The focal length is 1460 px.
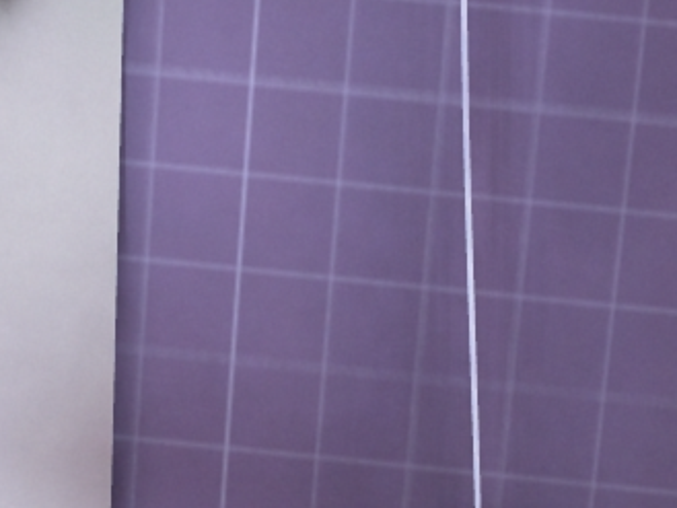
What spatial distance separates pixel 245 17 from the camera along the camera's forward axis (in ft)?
0.500

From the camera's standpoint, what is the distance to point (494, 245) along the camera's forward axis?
0.153 meters

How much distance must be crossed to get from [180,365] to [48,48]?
36 millimetres

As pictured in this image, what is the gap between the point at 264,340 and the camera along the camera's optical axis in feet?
0.516

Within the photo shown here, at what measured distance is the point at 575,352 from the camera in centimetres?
15.4

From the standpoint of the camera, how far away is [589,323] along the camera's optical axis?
153 mm

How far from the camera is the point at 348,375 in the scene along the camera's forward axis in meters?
0.157

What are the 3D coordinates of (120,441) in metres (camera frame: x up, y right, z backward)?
(-0.020, -0.024, -0.161)

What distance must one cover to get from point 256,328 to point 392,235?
18mm

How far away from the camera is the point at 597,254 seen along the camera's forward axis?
15.2 cm

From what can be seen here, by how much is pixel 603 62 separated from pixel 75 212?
57 mm

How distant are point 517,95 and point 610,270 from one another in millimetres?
21

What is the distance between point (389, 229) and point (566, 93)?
23mm

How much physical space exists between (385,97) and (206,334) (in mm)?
32

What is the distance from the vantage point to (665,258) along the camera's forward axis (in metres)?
0.151

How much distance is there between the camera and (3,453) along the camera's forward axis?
16.1 cm

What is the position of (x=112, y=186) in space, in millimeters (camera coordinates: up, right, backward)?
(7, -23, -155)

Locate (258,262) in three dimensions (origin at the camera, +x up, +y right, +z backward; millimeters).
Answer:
(-1, -8, -156)
